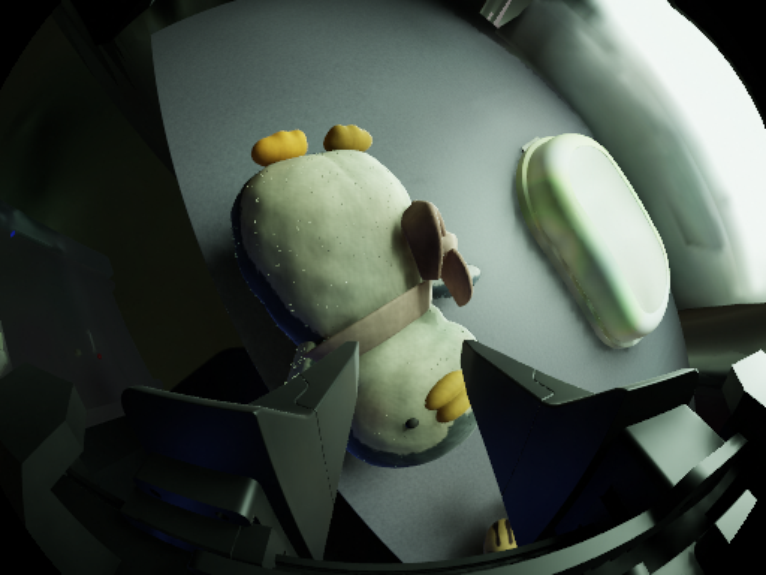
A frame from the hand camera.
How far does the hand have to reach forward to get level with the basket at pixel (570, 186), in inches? 7.2 inches
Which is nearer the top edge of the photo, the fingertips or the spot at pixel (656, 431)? the fingertips
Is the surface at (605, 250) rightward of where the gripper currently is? yes
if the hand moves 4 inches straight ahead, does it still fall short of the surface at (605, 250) yes
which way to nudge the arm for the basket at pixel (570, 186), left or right right
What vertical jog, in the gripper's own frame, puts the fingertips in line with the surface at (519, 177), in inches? 3.4 inches up
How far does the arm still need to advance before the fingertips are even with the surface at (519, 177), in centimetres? 22.5 centimetres
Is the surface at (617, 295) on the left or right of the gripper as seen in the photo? right
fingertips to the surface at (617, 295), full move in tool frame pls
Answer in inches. 9.8 inches right, 1.1 inches down, 5.7 inches forward
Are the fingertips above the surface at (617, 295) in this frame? no
